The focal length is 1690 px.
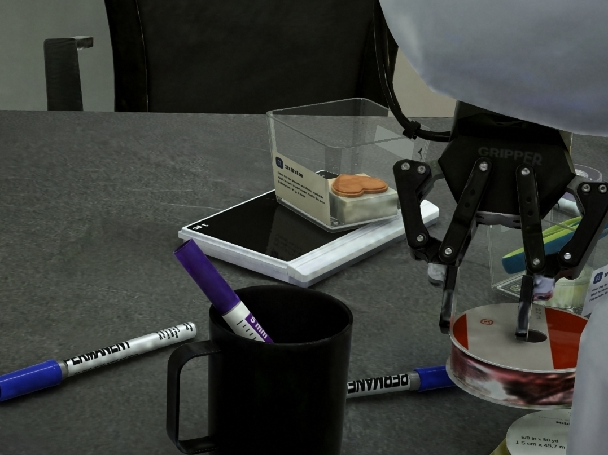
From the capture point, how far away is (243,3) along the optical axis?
2297 millimetres

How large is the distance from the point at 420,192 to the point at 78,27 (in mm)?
1850

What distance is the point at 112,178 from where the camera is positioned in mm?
1467

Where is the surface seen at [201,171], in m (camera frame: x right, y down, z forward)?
(-0.090, -0.050, 1.492)

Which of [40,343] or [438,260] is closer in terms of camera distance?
[438,260]

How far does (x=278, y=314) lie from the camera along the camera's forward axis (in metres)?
1.011

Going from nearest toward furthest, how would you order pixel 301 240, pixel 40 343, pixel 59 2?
pixel 40 343 → pixel 301 240 → pixel 59 2

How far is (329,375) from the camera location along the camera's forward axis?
951mm

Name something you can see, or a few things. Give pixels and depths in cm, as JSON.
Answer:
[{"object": "black mug", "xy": [280, 400], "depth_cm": 94.4}, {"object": "marker", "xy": [171, 335], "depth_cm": 115.4}]

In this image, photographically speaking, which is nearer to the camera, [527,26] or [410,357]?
[527,26]

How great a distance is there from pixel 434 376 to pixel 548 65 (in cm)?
67.5

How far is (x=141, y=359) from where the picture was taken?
1.140 m

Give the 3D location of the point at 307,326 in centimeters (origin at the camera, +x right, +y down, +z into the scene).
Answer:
(0.2, 5.9, 101.0)

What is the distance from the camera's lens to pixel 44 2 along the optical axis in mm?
2798

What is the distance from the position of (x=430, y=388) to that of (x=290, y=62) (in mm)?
1273

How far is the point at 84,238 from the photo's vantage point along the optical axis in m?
1.331

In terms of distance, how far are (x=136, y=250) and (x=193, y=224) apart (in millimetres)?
50

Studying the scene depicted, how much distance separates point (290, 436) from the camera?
954 millimetres
